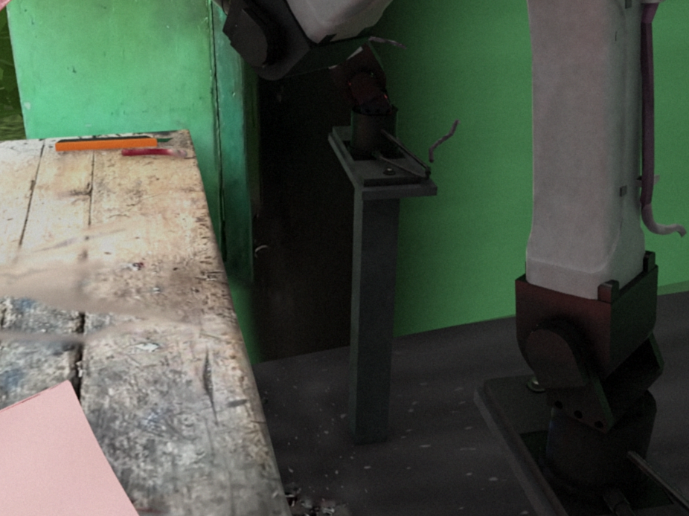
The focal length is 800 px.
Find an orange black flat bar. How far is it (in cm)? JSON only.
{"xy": [138, 140], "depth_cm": 110.0}
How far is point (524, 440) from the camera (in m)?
0.554
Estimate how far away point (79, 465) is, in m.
0.482
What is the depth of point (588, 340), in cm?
46.6
